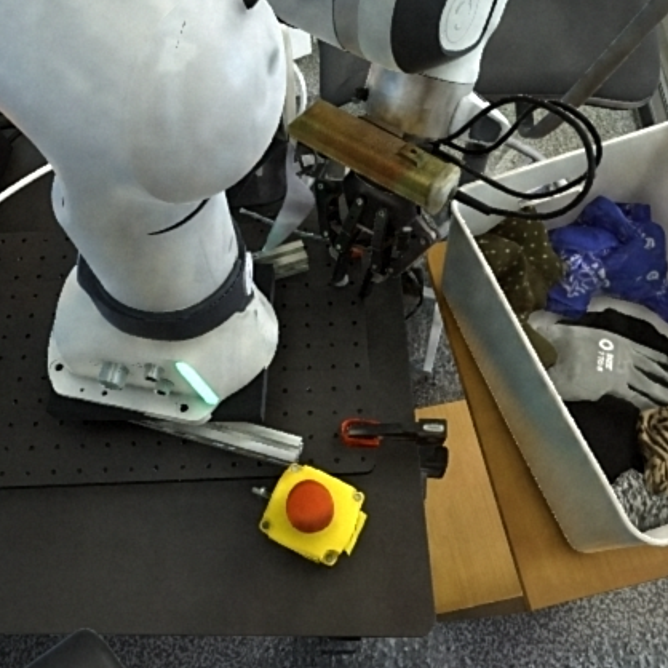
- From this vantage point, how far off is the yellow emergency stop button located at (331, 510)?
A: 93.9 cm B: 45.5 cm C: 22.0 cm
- B
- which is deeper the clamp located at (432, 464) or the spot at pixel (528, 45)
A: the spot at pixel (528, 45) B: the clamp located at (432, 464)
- A
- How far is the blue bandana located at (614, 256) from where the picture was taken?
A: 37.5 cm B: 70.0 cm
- B
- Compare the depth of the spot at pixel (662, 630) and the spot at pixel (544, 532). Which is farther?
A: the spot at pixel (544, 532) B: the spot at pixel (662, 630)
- B
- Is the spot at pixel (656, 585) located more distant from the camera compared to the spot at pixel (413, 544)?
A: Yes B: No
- A
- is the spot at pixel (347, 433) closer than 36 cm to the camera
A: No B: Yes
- A
